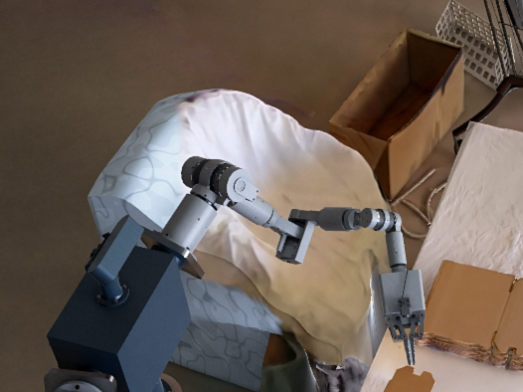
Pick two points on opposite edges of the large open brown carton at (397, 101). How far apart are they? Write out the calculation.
Physical span ≈ 35.6 cm
Endpoints: (365, 75), (442, 137)
Span in pixels = sqrt((442 - 365)^2 + (137 - 75)^2) = 99 px
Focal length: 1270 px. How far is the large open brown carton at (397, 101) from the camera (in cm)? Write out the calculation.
Distance = focal length * physical span / span in pixels = 1270 * 35.6 / 99 = 456.7 cm
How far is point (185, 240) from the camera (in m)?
2.75
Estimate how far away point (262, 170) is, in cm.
380.0
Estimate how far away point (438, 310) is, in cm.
313.7
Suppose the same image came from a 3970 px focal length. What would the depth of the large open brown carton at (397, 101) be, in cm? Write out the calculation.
Distance = focal length * physical span / span in pixels = 3970 * 35.6 / 99 = 1427.6 cm
